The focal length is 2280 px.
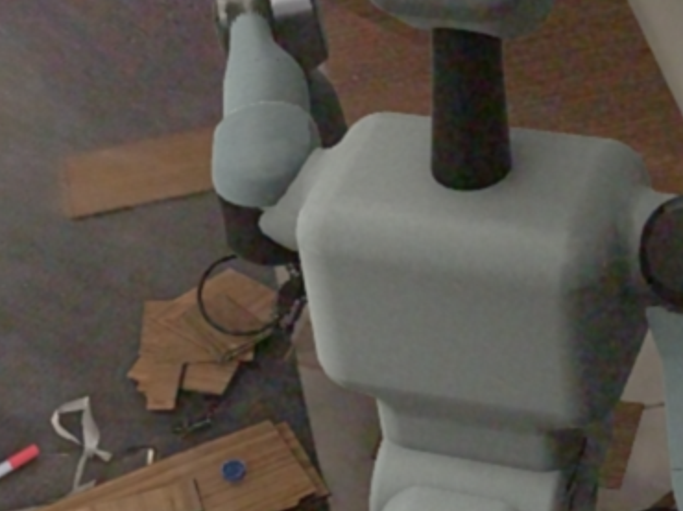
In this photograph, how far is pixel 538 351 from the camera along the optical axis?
2029 mm

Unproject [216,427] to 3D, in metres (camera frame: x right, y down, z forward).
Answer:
(-0.165, 0.227, 3.008)

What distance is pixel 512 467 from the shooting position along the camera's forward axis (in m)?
2.18

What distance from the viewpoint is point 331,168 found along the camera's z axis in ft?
6.88

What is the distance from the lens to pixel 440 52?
1.99 metres

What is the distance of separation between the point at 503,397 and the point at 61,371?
1.18 metres

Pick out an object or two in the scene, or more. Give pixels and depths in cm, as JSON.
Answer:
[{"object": "wood offcut strip", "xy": [187, 493], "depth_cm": 286.7}, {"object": "white loose strips", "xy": [91, 432], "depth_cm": 301.5}, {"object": "wood plank", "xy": [120, 166], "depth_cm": 347.8}]

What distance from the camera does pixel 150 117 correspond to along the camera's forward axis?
3575 mm

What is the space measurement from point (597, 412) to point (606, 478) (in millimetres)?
789

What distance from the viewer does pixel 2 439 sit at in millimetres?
3041

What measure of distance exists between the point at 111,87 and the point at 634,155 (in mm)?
1719

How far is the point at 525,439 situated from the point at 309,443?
0.84 m

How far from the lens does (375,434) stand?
295.7cm

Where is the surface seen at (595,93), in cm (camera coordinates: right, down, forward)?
(38.5, -24.6, 346.7)

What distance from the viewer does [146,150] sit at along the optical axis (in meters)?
3.50
